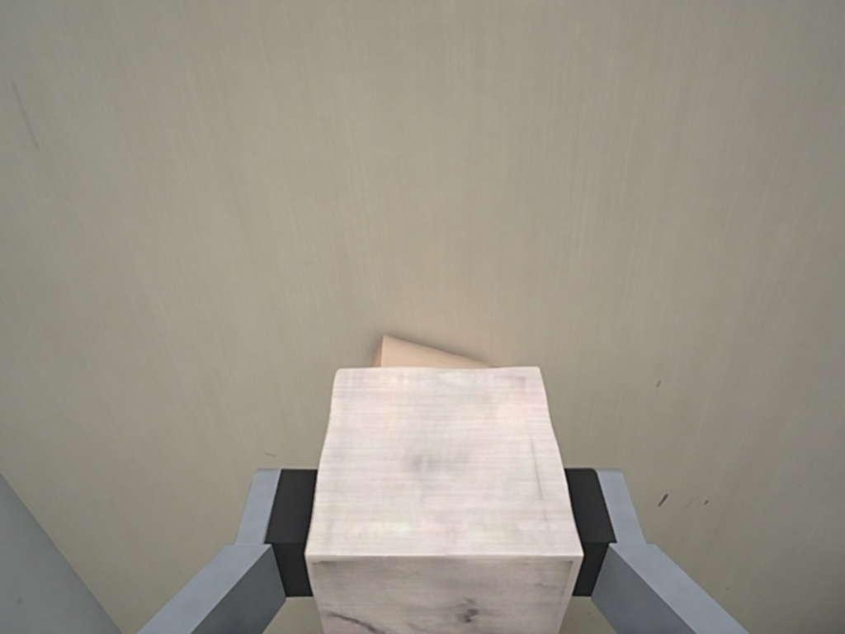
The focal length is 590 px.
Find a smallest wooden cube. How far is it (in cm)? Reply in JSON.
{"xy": [438, 480], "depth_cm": 9.4}
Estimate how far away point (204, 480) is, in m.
0.41
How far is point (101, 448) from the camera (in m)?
0.39
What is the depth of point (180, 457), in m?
0.40
